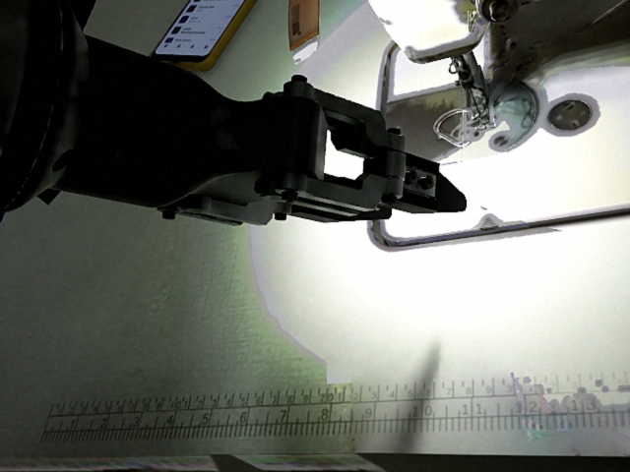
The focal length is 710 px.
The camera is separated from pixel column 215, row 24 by 61 centimeters.
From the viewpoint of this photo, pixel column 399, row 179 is 26 centimeters away.
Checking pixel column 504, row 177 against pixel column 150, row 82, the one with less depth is pixel column 150, row 82.
